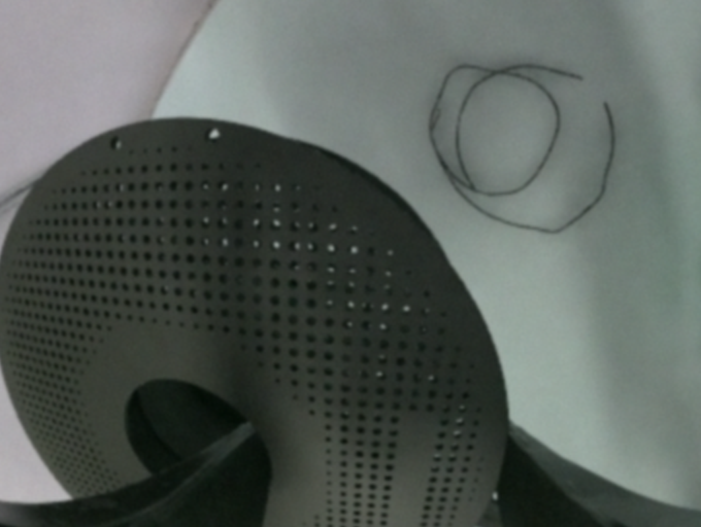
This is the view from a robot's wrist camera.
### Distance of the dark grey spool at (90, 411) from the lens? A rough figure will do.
0.11 m

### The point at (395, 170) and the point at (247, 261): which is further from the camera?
The point at (395, 170)

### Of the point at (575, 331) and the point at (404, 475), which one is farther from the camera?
The point at (575, 331)

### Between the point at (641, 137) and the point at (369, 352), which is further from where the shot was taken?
The point at (641, 137)

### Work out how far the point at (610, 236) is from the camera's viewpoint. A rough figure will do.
0.20 m

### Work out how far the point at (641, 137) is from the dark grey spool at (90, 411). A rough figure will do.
0.28 m

